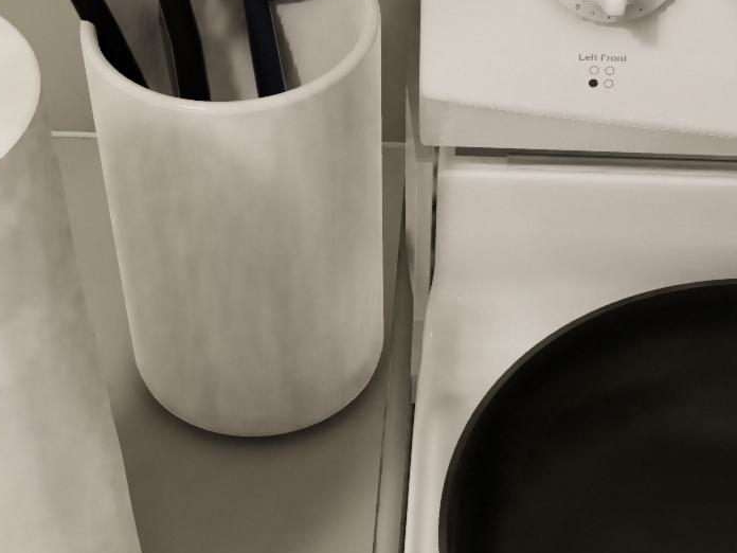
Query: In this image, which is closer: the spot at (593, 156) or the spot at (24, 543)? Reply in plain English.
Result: It's the spot at (24, 543).
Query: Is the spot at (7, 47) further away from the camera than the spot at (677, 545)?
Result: No
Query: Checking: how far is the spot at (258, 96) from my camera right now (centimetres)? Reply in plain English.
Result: Roughly 70.6 cm.
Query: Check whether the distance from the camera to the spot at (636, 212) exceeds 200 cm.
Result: No
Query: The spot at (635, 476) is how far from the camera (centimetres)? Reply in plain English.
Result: I'd estimate 70.3 cm.
